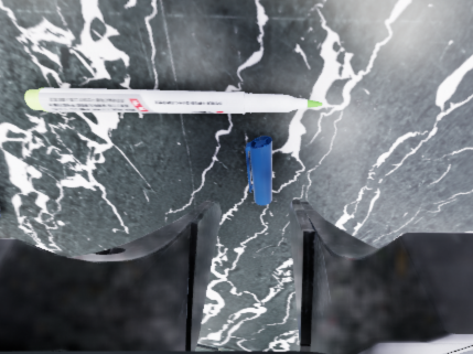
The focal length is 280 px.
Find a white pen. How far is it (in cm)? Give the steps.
Pixel: (131, 102)
Edge pixels: (25, 99), (322, 102)
Size in pixels = sqrt((322 - 25)**2 + (102 - 99)**2) = 297 px
Physical size ~ 13.5 cm
Distance from the camera = focal length * physical size / size in pixels = 280 * 13.5 / 297 = 12.7 cm
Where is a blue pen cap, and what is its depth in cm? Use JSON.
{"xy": [265, 152], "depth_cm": 14.0}
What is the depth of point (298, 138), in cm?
14.8
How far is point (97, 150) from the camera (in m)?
0.153
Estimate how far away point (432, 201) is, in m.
0.177
